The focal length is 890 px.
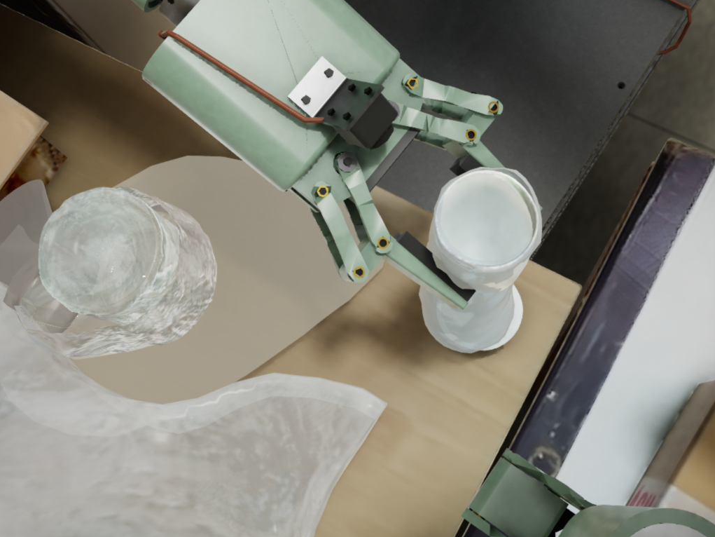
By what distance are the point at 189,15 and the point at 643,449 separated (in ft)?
1.36

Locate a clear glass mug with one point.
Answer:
(115, 252)

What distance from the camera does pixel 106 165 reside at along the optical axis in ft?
2.39

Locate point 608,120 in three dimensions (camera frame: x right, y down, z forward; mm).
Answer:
(324, -191, 1150)

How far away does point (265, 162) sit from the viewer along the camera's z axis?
1.476ft

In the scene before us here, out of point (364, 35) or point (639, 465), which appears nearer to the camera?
point (364, 35)

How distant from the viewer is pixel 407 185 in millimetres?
1170

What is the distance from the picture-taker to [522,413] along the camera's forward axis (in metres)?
1.44

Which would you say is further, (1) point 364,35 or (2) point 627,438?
(2) point 627,438

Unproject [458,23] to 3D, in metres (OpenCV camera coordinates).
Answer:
(0.137, -0.332, 1.208)

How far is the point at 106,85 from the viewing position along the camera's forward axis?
74.3 cm

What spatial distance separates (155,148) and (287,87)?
30.9 cm

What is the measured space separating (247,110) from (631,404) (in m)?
0.35

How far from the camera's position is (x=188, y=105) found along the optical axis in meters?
0.44

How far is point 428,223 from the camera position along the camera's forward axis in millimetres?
680

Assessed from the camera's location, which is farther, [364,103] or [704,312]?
[704,312]

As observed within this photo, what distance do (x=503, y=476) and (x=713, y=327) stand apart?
332 millimetres

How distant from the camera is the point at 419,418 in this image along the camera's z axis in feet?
2.13
